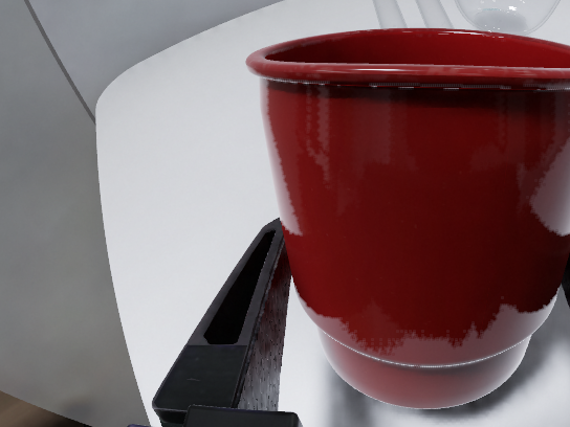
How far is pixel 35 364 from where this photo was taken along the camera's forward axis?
19.26 inches

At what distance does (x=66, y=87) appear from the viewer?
0.317m

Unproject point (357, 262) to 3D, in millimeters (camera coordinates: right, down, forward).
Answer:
(13, 9, 74)

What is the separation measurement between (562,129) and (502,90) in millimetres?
14

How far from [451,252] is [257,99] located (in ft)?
0.666

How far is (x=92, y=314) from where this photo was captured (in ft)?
1.626

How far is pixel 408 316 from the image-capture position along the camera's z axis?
7.5cm

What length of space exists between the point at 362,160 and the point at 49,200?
1.312 feet

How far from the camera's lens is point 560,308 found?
0.411 ft

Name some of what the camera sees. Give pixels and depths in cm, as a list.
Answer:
- dark red cup (440,266): 6.7 cm

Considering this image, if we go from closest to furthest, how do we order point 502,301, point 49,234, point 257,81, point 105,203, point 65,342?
point 502,301
point 105,203
point 257,81
point 49,234
point 65,342

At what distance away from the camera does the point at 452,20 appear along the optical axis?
0.880 feet

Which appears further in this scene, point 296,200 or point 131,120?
point 131,120

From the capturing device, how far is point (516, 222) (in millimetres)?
61

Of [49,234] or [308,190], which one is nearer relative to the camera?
[308,190]

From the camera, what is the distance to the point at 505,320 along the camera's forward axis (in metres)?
0.073

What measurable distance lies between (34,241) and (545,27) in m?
0.509

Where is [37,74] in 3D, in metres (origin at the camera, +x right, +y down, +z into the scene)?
(-0.213, -0.119, 0.296)
